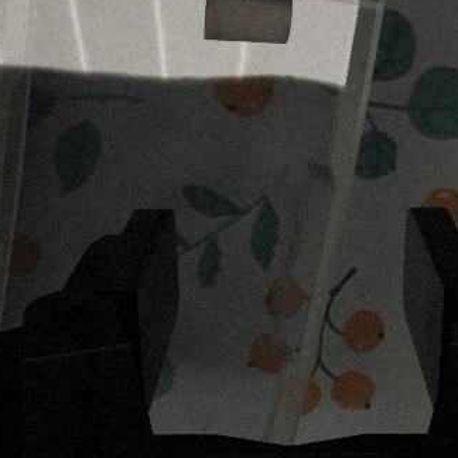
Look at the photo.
How long is a straight line from the fingertips to the surface at (x=287, y=34)? 13.8 centimetres.
Guess how far the surface at (x=255, y=10) is from the lens. 27.3 centimetres.
Does the surface at (x=219, y=30) appear on the left or right relative to the tool tip? Left.
Which way and how far, horizontally and vertically, to line the fingers up with the surface at (x=255, y=10)? Left 1.2 centimetres and up 2.9 centimetres.
Along the approach axis only, how far from the fingertips to the surface at (x=219, y=30)? 13.4 centimetres.
Which way in the onboard image, up or down, gets the tool pointing at the surface at (x=219, y=30)? Up.
